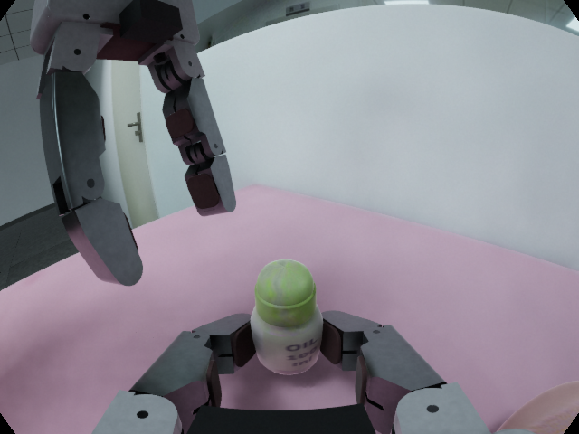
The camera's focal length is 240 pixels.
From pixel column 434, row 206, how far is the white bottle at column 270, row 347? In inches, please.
18.9 inches
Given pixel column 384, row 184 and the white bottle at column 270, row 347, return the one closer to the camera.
the white bottle at column 270, row 347
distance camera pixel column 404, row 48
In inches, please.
15.2 inches
